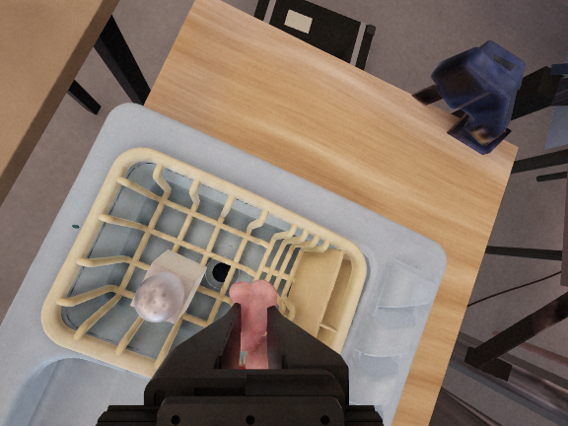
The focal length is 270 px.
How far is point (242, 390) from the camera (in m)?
0.09
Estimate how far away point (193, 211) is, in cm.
22.8
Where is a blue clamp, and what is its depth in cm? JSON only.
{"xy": [481, 96], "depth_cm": 24.4}
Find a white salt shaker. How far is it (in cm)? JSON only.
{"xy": [166, 284], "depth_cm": 15.0}
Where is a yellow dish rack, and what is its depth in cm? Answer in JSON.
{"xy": [330, 291], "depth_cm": 18.7}
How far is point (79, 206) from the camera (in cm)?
17.4
